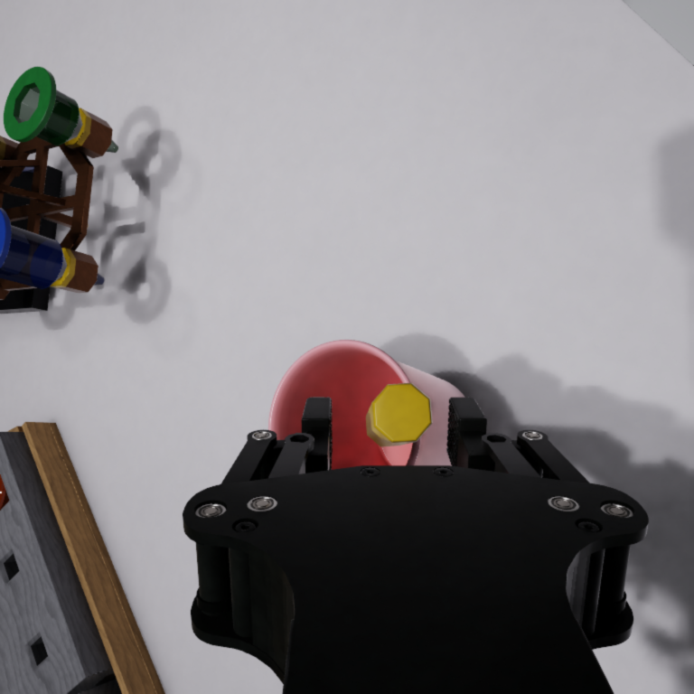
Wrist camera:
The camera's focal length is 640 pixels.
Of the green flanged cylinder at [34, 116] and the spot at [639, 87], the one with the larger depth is the green flanged cylinder at [34, 116].
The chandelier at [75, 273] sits 380 mm from the camera.
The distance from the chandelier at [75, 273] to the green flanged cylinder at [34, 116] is 89 mm.
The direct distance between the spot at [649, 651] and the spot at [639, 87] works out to 242 mm.
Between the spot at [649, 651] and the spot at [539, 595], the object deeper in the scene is the spot at [649, 651].
